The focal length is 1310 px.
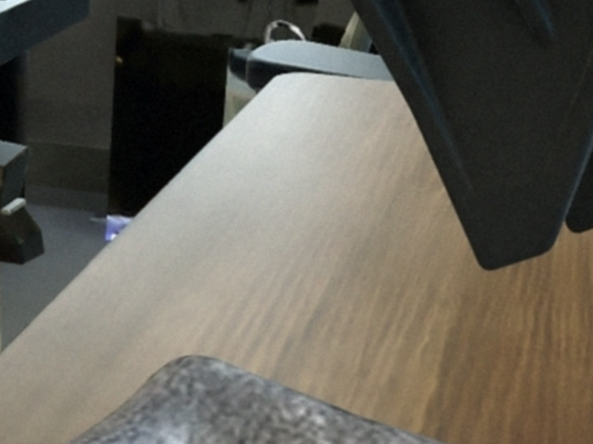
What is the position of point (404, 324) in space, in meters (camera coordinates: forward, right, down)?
(0.359, 0.029, 0.028)

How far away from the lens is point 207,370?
9.99 inches

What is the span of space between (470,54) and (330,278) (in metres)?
0.19

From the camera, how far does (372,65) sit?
36.32 inches

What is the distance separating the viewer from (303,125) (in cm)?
54.6

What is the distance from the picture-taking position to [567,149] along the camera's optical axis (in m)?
0.20

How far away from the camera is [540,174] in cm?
20.0

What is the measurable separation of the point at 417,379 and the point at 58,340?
0.09 meters

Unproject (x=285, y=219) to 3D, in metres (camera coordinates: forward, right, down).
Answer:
(0.434, -0.004, -0.001)

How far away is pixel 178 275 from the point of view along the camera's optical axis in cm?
38.2

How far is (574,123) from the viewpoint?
19.5 cm

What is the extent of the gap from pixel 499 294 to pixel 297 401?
148mm

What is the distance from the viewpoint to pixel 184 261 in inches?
15.47

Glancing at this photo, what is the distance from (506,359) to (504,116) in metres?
0.15

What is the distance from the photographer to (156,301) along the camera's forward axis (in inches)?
14.29

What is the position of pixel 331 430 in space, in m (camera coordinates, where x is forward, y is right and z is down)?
(0.241, 0.007, 0.038)
